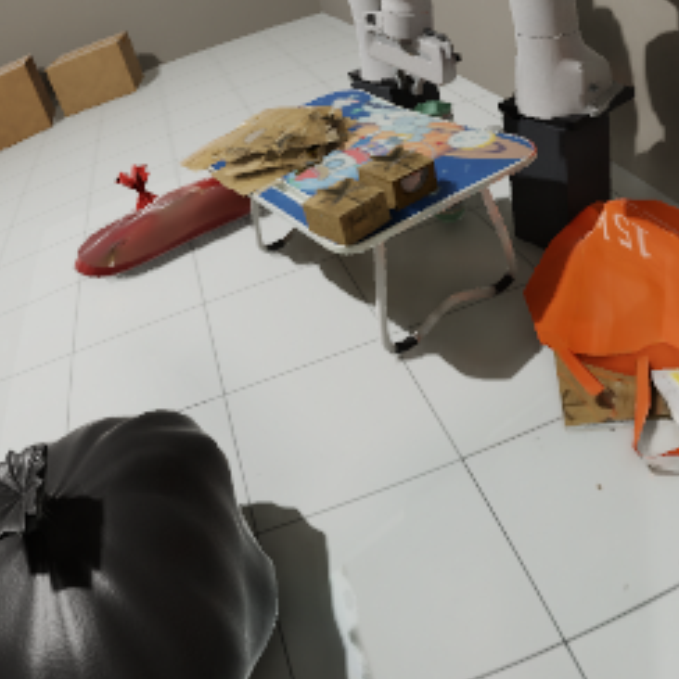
Question: How do the flattened brown cardboard @ (271, 132) and the brown box @ (416, 182) compare, which is closer to the camera?
Answer: The brown box

Question: depth check: the red sack @ (162, 229) beyond the point at (198, 365)?
Answer: Yes

Question: What's the depth to the point at (313, 457) in cm? Roughly is fine. Say it as you would aloud.
Answer: Ninety-five centimetres

Question: What's the range from the camera to the point at (32, 424) in cm? Roughly is fine. Say it as you would aloud.
Answer: One hundred fifteen centimetres

Question: Range to the point at (59, 162) in cm? Roughly is fine. Say it as you would aloud.
Answer: Two hundred forty centimetres

Question: How far away from the viewer does the point at (154, 377) sit in cm? Roughly is fine. Say it as you would aloud.
Answer: One hundred eighteen centimetres

Question: Tell me how far into the scene the point at (107, 176) sits, measured from the camera. (Unit: cm) Roughly is fine. Say it as you would aloud.
Answer: Two hundred ten centimetres

Question: Let me know the depth of the point at (474, 299). (Unit: cm) Roughly is fine. Say it as you would aloud.
Answer: One hundred fifteen centimetres

